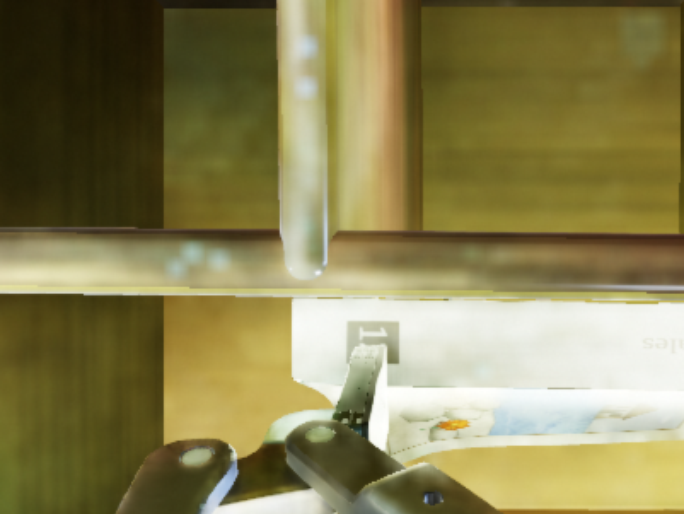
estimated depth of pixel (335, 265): 0.071 meters
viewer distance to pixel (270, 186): 0.327 meters
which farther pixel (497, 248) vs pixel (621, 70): pixel (621, 70)
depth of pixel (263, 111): 0.330 meters
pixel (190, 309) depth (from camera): 0.330 meters
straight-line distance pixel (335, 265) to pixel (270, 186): 0.260 meters
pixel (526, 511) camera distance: 0.299 meters
